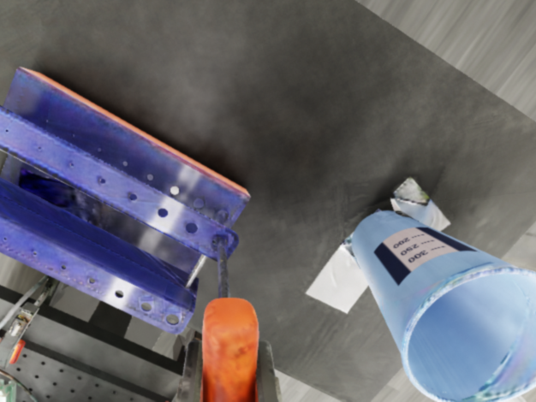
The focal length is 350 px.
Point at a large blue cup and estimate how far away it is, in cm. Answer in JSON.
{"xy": [497, 334], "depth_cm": 22.7}
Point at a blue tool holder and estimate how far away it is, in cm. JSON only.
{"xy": [91, 217], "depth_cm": 31.7}
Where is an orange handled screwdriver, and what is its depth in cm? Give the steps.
Location: (230, 333)
Endpoints: (203, 319), (257, 319)
Size in pixels = 257 − 203 = 54 px
Real size ≈ 1.7 cm
Distance from the camera = focal length × real size ÷ size in pixels = 350 × 1.7 ÷ 54 = 11.0 cm
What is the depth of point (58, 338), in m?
0.466
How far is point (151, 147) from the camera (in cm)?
26.3
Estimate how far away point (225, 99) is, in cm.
28.5
